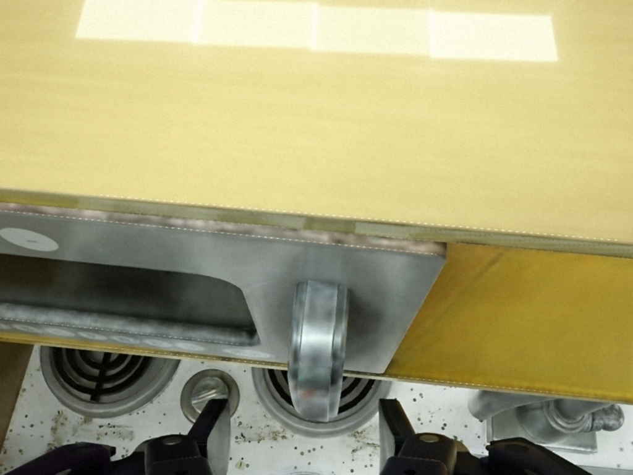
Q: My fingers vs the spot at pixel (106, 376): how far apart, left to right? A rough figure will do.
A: left 19 cm
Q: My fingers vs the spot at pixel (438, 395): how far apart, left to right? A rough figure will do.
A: right 12 cm
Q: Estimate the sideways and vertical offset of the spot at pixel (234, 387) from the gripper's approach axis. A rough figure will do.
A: left 7 cm, down 8 cm
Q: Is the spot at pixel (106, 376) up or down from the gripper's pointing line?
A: down
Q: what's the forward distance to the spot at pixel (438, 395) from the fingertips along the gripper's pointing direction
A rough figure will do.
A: 35 cm
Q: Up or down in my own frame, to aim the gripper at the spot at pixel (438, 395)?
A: down
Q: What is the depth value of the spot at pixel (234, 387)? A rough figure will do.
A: 53 cm
